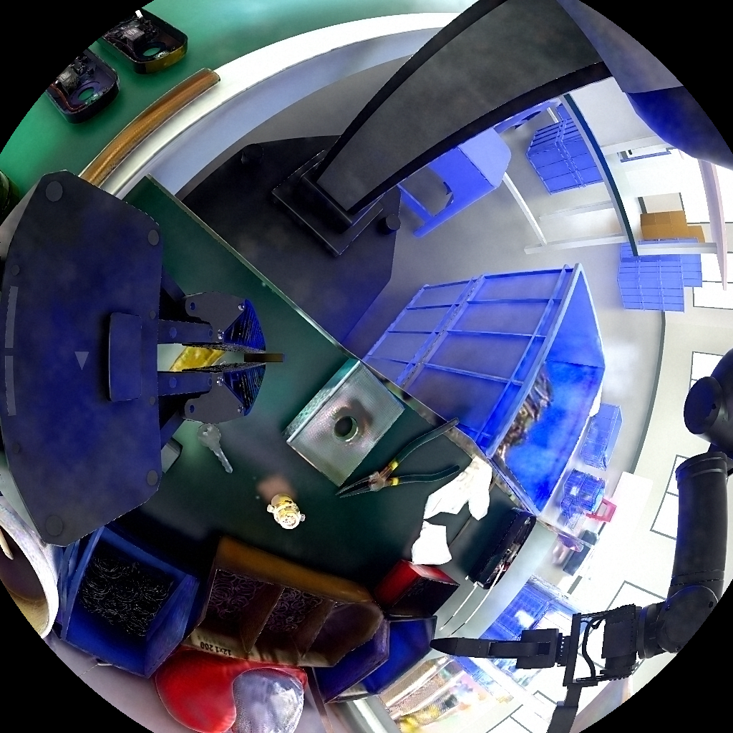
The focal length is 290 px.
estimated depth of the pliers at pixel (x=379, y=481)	32.1 centimeters
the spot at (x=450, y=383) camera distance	69.2 centimeters
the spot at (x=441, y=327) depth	90.4 centimeters
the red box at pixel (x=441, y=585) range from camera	39.2 centimeters
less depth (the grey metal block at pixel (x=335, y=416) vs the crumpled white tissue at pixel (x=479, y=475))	the grey metal block
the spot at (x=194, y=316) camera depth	10.3 centimeters
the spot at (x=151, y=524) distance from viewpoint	21.1 centimeters
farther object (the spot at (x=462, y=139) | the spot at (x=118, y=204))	the spot at (x=462, y=139)
